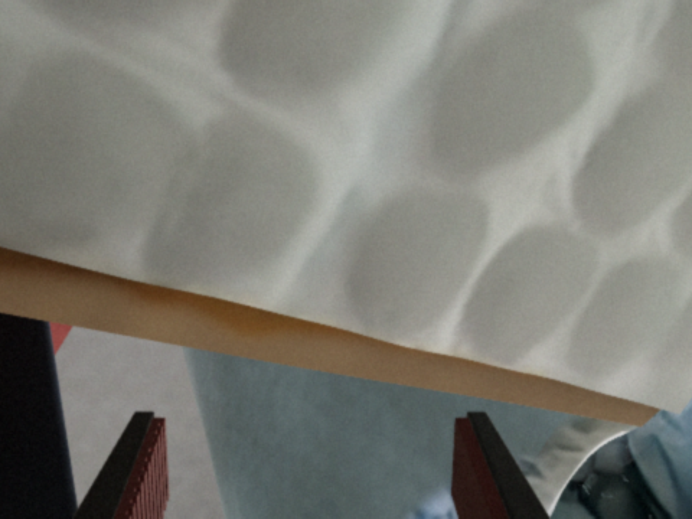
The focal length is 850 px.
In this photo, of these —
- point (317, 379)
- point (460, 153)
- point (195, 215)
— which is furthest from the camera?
point (317, 379)

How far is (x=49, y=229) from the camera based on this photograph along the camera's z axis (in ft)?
0.713

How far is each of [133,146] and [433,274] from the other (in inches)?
4.24

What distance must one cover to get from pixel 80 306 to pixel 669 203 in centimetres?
20.0

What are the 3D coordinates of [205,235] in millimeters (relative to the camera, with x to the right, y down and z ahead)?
(-39, -7, 236)

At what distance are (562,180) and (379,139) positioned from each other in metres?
0.070

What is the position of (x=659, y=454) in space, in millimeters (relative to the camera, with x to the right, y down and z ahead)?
(406, 253, 1121)

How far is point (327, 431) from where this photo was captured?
26.34 inches

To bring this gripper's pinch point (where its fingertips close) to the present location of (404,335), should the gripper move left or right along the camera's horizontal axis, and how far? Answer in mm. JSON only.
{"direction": "right", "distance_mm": 28}

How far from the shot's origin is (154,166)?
0.219m

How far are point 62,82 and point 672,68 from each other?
18.2 cm

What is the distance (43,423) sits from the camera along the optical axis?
0.620 metres

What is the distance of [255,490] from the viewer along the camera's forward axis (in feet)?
2.341

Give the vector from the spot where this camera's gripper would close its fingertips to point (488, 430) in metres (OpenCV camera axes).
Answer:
(0.041, -0.007, -0.016)

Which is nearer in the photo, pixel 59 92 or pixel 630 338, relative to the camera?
pixel 59 92

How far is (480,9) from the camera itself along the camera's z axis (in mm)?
231

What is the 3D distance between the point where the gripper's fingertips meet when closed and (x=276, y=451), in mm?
515

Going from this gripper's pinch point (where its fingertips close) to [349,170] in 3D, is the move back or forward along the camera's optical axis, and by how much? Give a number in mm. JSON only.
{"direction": "forward", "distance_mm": 32}

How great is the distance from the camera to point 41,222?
0.706 ft

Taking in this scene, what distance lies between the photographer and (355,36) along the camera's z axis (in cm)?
22.0

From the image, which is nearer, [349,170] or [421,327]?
[349,170]

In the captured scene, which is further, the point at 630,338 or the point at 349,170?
the point at 630,338

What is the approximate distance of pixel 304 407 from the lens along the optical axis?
2.295 feet

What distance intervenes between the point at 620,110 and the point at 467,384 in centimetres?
11.5

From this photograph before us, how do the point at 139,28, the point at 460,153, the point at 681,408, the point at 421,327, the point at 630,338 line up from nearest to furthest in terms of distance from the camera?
1. the point at 139,28
2. the point at 460,153
3. the point at 421,327
4. the point at 630,338
5. the point at 681,408

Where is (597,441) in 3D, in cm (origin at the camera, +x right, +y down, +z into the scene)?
(15.1, 10.9, 51.6)

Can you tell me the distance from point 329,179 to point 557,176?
79 mm
